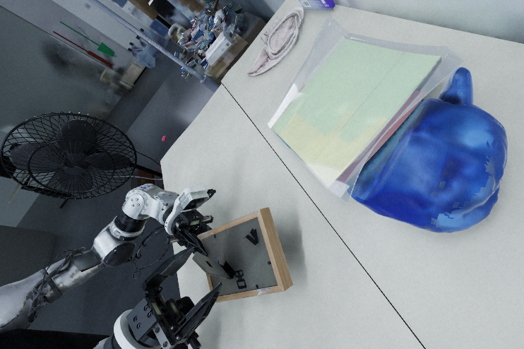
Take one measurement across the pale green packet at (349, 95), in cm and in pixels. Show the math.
Physical size ~ 28.0 cm
Edges: (298, 158), (393, 41)
Size in pixels = sqrt((393 - 298)**2 + (158 - 41)**2) = 151 px
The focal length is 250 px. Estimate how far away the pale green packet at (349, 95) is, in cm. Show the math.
Distance = focal length * physical size / size in pixels = 250 * 28.0 / 151 = 46.4 cm
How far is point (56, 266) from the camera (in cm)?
50.3
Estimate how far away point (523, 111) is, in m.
0.331
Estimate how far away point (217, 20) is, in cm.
164.0
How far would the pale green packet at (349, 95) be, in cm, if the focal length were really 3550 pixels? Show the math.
Distance = focal length * physical size / size in pixels = 3550 * 28.0 / 151 = 658.3 cm
